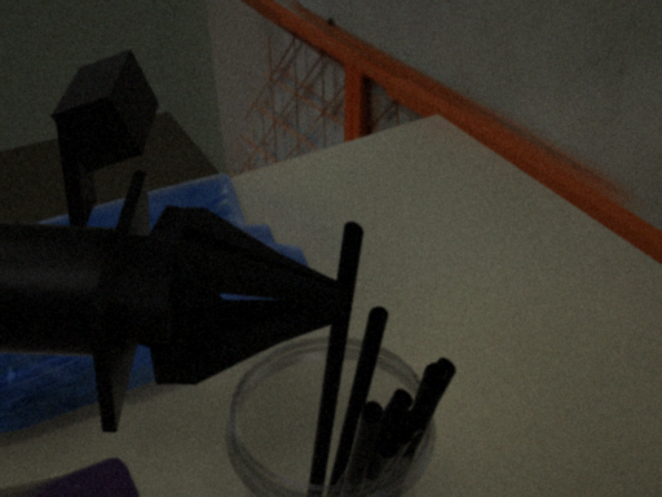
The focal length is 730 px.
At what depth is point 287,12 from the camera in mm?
1417

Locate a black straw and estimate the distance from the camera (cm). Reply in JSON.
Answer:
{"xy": [322, 432], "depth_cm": 37.9}

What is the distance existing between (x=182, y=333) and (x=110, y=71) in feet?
0.355

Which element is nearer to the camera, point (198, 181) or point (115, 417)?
point (115, 417)

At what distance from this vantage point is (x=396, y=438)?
0.996 ft

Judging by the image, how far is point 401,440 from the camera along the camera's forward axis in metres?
0.303

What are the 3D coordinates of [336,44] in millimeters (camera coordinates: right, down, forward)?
(10, -356, 1273)

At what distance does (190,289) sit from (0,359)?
1.248 ft

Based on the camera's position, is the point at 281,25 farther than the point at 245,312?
Yes

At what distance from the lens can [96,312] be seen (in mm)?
264

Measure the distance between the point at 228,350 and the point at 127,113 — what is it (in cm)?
11.6

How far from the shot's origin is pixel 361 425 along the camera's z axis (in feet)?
0.926

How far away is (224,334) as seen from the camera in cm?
33.1

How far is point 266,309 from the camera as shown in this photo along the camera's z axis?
34.1 cm

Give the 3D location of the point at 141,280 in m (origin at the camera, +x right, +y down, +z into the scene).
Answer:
(-0.073, 0.012, 0.282)

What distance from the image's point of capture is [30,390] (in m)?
0.572

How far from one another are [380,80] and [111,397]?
3.046ft

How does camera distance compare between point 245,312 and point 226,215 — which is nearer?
point 245,312
